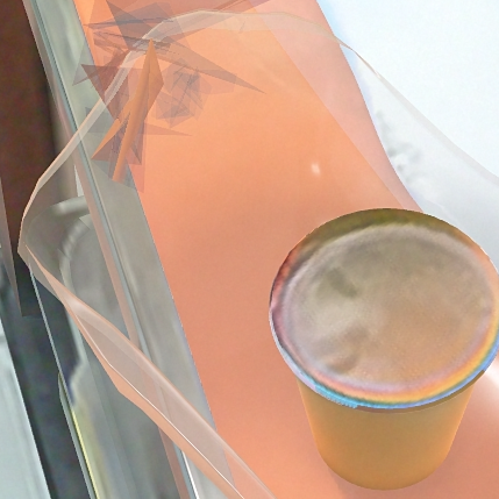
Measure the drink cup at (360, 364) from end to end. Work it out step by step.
Physical size ~ 11.1 cm
Opposite edges: (318, 451), (434, 216)
Size in the image = sqrt((434 - 318)**2 + (451 - 216)**2) = 262 px
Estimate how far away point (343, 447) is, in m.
1.058
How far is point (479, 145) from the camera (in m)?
1.181
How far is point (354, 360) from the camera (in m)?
1.013
